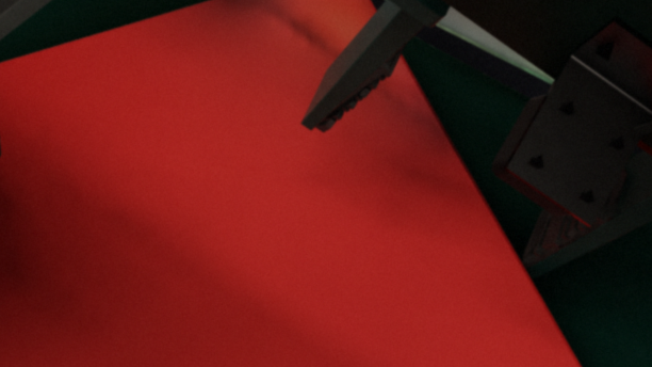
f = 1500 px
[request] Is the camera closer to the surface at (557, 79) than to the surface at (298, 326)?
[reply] Yep
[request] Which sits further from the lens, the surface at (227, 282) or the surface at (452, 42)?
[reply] I'd go with the surface at (452, 42).
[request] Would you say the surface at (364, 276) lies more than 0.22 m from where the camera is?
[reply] Yep
